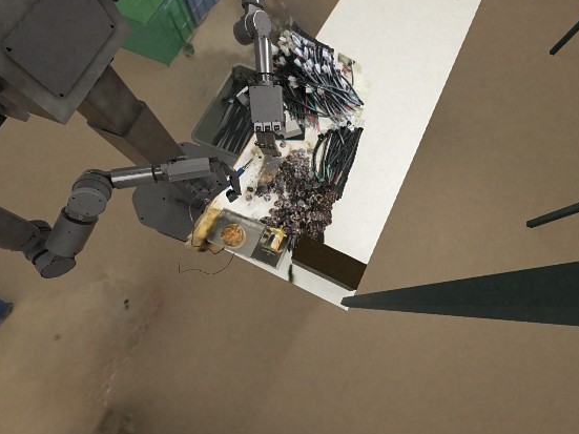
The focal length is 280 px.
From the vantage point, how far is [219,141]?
1697 mm

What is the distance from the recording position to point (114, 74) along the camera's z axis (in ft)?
2.782

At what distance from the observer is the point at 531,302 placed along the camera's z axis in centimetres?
14.4

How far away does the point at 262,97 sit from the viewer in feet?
2.848

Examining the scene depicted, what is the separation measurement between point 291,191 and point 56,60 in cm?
68.0

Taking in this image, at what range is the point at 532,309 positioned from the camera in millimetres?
146

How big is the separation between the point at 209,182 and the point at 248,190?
23.68 inches

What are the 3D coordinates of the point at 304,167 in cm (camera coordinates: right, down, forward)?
(6.9, -18.2, 107.6)

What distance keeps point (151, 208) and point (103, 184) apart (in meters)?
0.903

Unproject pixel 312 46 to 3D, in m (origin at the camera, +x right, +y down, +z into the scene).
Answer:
(0.104, -0.656, 1.113)

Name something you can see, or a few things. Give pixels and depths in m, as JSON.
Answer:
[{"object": "black cables", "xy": [335, 151], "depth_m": 1.070}, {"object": "dark brown box", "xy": [323, 261], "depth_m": 0.852}, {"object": "green crate", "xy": [162, 27], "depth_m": 2.158}, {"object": "grey metal box", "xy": [265, 247], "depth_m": 0.885}]

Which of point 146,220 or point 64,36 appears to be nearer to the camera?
point 64,36

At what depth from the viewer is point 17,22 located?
0.595 metres

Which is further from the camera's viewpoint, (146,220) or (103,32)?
(146,220)

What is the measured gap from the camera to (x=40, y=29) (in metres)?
0.629

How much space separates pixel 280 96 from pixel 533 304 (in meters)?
0.833

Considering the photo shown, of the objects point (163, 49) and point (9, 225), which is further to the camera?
point (163, 49)

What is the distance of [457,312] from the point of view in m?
0.239
